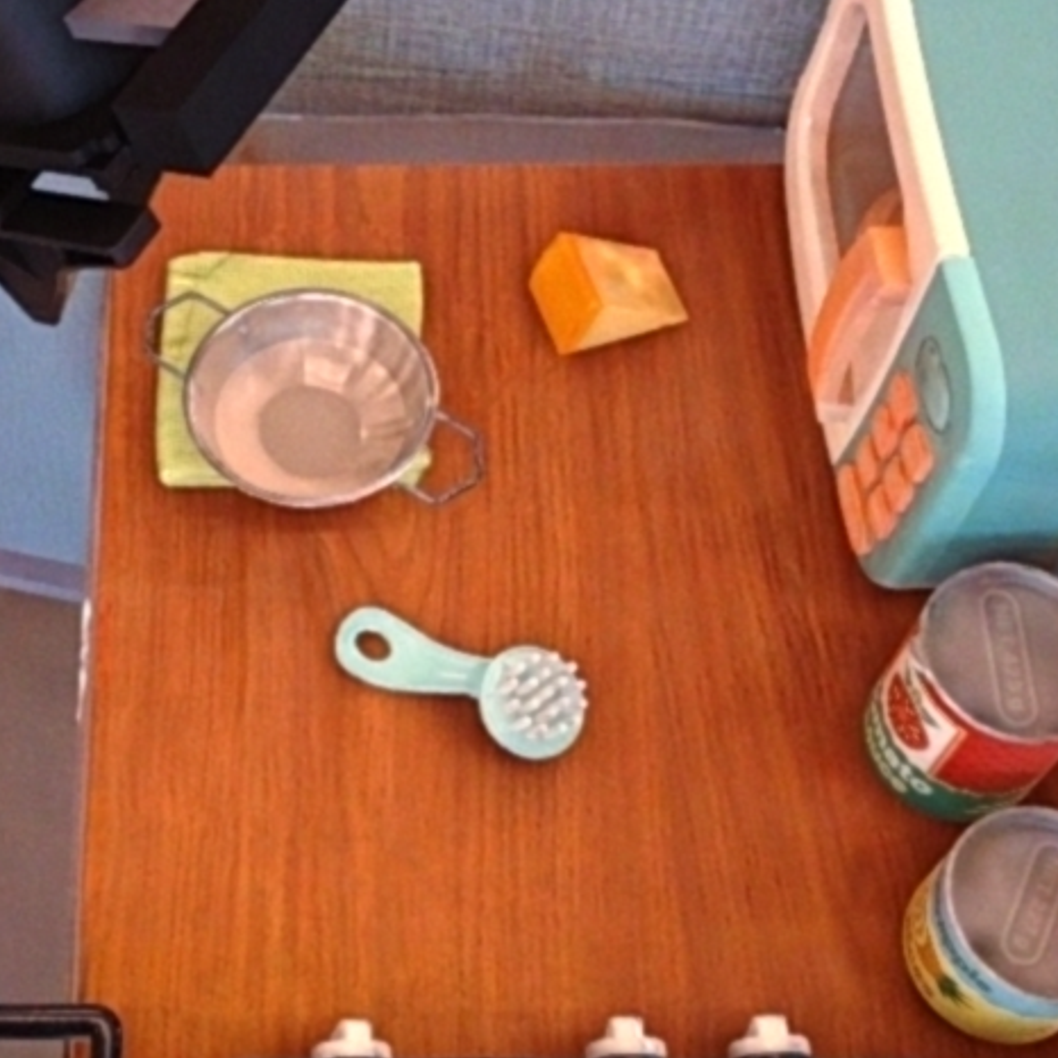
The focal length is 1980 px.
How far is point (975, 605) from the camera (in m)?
0.685
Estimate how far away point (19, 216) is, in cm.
64.5
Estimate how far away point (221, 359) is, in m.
0.791
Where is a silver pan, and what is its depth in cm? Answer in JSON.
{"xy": [321, 412], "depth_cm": 79.7}
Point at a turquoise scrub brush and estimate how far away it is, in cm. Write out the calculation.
Location: (523, 711)
Edge pixels: (336, 653), (583, 715)
Size in pixels = √((583 - 336)² + (715 - 653)²) = 255 px
Real size ≈ 9.4 cm
Depth = focal length · real size / size in pixels = 1980 · 9.4 / 255 = 73.0 cm
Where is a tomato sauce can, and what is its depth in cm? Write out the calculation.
Location: (900, 736)
Edge pixels: (876, 684), (1030, 788)
Size in pixels = √((1030 - 876)² + (788 - 684)²) = 186 px
Real size ≈ 6.2 cm
Depth = focal length · real size / size in pixels = 1980 · 6.2 / 186 = 66.0 cm
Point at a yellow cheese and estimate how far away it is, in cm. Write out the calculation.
Location: (584, 275)
Edge pixels: (590, 238), (618, 337)
Size in pixels = √((618 - 590)² + (337 - 238)²) = 103 px
Real size ≈ 4.3 cm
Depth = focal length · real size / size in pixels = 1980 · 4.3 / 103 = 82.7 cm
